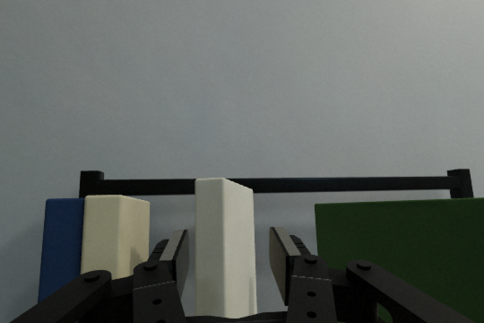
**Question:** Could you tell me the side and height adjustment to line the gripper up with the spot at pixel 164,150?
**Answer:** 85 millimeters to the left; 26 millimeters up.

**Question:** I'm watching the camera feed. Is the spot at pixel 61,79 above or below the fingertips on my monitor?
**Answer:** Above.

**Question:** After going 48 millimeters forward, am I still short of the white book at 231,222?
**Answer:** Yes.

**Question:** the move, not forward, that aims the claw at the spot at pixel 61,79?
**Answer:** 224 millimeters to the left; 124 millimeters up.

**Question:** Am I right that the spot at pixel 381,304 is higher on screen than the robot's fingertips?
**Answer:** No.

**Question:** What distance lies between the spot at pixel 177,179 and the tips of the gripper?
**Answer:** Roughly 223 millimeters.

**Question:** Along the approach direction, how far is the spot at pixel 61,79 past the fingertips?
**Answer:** Roughly 287 millimeters.

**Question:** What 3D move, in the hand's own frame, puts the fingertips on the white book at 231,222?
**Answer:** 3 millimeters to the right; 14 millimeters down; 80 millimeters forward.

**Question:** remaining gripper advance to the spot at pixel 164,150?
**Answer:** Roughly 272 millimeters.

